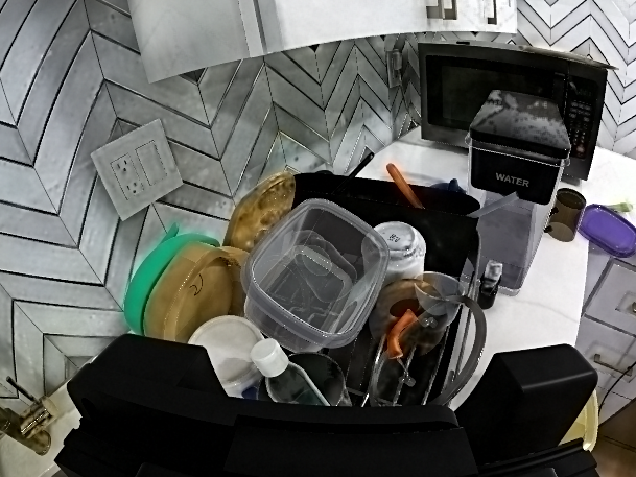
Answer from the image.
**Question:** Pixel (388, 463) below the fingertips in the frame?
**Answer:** yes

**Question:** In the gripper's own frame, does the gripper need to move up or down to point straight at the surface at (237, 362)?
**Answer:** down

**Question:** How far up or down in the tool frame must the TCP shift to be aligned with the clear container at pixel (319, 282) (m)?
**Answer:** 0.025 m down

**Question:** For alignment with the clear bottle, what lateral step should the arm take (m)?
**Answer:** 0.042 m to the left

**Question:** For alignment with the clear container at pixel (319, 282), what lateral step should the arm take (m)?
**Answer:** 0.025 m to the left

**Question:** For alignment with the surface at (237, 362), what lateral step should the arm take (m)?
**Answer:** 0.090 m to the left

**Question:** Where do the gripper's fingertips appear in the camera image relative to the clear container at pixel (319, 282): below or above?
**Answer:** below

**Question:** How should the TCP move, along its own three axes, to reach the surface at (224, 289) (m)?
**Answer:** 0.133 m to the left / 0.035 m down / 0.190 m forward

